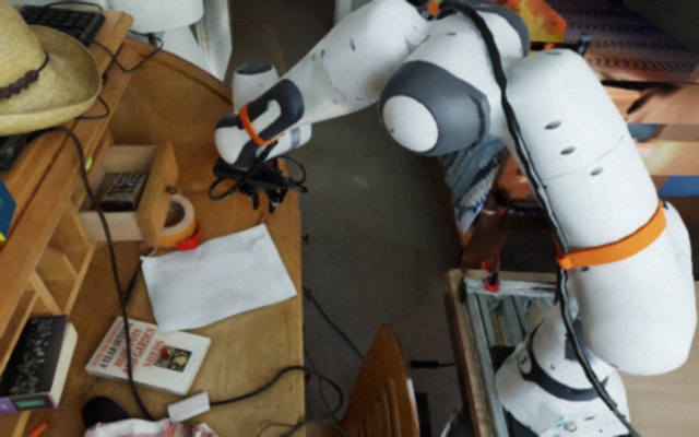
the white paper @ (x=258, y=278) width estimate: 27.3 centimeters
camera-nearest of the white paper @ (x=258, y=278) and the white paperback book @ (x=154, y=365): The white paperback book
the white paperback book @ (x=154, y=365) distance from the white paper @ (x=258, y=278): 26.1 centimeters
